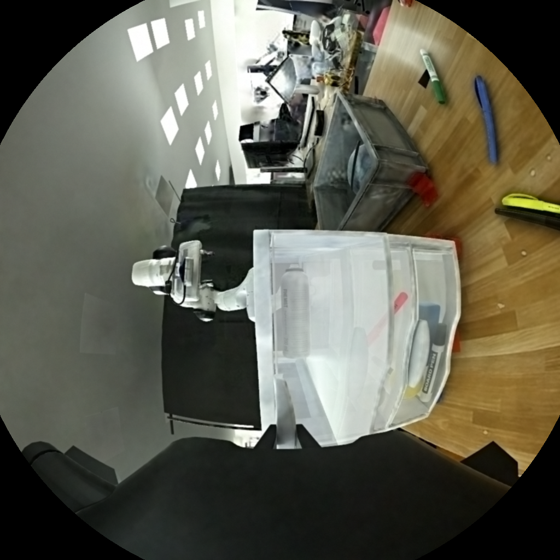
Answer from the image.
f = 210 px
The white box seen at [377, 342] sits 5 in from the camera.
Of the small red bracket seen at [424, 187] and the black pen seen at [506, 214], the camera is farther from the small red bracket.
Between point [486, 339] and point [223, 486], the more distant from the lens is point [486, 339].
